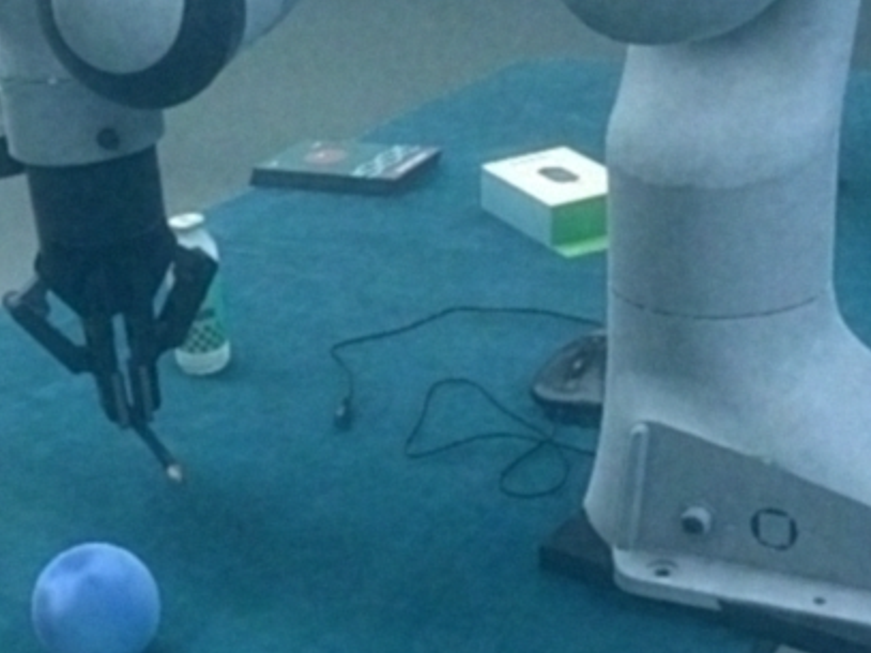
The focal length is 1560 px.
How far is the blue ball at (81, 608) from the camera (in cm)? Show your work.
True span ≈ 6.5 cm
Edges: (32, 608), (159, 608)
Span in the image = 159 − 32 = 127 px
Distance = focal length × true span ÷ span in the image = 1560 × 6.5 ÷ 127 = 79.8 cm
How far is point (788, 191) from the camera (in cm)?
73.3
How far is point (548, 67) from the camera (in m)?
1.808
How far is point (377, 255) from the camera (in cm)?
131.9
